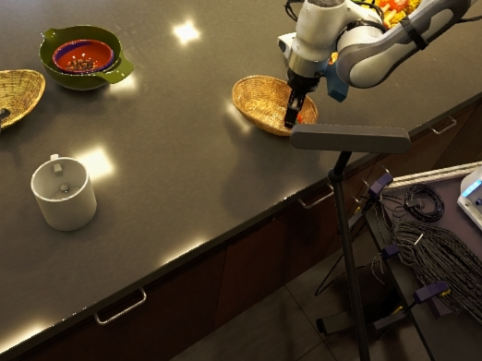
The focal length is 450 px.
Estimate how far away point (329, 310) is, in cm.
174.8
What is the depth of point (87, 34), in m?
1.15
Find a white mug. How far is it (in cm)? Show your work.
Position in the image: (66, 181)
Edge pixels: (49, 158), (81, 227)
Span in the image = sqrt((81 - 49)**2 + (227 - 158)**2) = 76 px
Physical span ~ 14.6 cm
Distance from the camera = focal length * physical span / span in the image = 450 * 14.6 / 76 = 86.4 cm
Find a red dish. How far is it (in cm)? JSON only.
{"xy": [105, 53], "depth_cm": 114.0}
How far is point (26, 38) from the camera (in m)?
1.20
